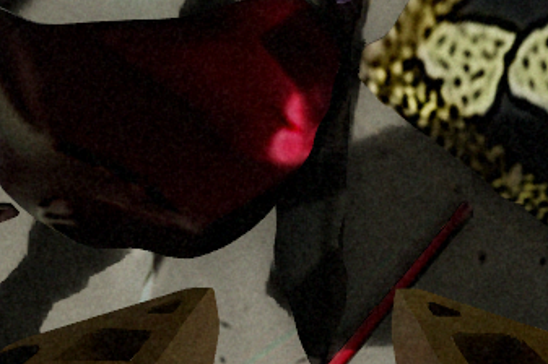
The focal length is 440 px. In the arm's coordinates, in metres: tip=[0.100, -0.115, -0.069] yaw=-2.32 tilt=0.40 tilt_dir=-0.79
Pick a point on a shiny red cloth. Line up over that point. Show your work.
Shiny red cloth: pixel (233, 125)
Where the gripper would land: (303, 265)
Error right in the picture ≈ -0.017 m
Error up in the picture ≈ 0.039 m
Picture right, in the arm's axes = (cos(yaw), sin(yaw)) = (cos(-2.32), sin(-2.32)) = (-0.681, -0.732)
Picture up, in the arm's axes = (-sin(yaw), cos(yaw)) = (0.732, -0.681)
Move = error right × picture right + error up × picture up = -0.017 × (-0.681, -0.732) + 0.039 × (0.732, -0.681) = (0.040, -0.014) m
New position = tip + move = (0.100, -0.115) + (0.040, -0.014) = (0.140, -0.129) m
Length of the move = √(0.040² + (-0.014)²) = 0.042 m
Lined up before the move (within 0.02 m)? 0.042 ≥ 0.02, so no
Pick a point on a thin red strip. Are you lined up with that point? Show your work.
Thin red strip: pixel (456, 225)
Where the gripper would land: (303, 265)
Error right in the picture ≈ 0.043 m
Error up in the picture ≈ 0.011 m
Picture right, in the arm's axes = (cos(yaw), sin(yaw)) = (cos(-2.32), sin(-2.32)) = (-0.681, -0.732)
Picture up, in the arm's axes = (-sin(yaw), cos(yaw)) = (0.732, -0.681)
Move = error right × picture right + error up × picture up = 0.043 × (-0.681, -0.732) + 0.011 × (0.732, -0.681) = (-0.021, -0.039) m
New position = tip + move = (0.100, -0.115) + (-0.021, -0.039) = (0.079, -0.154) m
Length of the move = √((-0.021)² + (-0.039)²) = 0.044 m
Lined up (within 0.02 m)? 0.044 ≥ 0.02, so no
